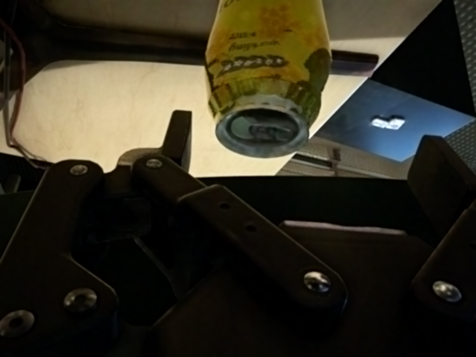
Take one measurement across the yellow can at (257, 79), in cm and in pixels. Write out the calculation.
Actual size: about 7.2 cm
Edges: (204, 79), (328, 79)
Size in the image = 328 - 204 = 124 px
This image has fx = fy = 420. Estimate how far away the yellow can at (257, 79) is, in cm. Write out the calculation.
Depth = focal length * actual size / size in the image = 420 * 7.2 / 124 = 24.4 cm
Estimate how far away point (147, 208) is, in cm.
11.5
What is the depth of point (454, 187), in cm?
13.4
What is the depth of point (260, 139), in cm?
25.3
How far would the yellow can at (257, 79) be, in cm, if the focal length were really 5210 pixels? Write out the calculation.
Depth = focal length * actual size / size in the image = 5210 * 7.2 / 124 = 302.5 cm
